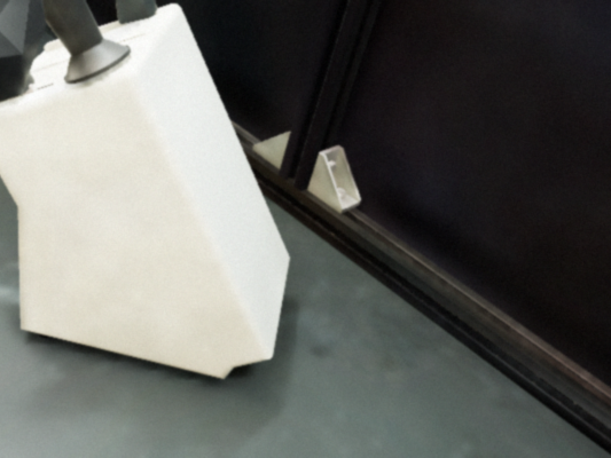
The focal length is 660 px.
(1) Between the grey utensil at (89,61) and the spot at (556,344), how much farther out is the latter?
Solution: Around 14.0 cm
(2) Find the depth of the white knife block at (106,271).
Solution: Around 26.3 cm
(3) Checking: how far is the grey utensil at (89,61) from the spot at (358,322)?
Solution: Around 19.7 cm
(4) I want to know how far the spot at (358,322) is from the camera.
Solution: Around 35.3 cm
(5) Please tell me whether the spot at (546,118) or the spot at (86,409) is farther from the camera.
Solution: The spot at (546,118)
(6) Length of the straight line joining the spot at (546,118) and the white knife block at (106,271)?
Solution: Around 21.3 cm
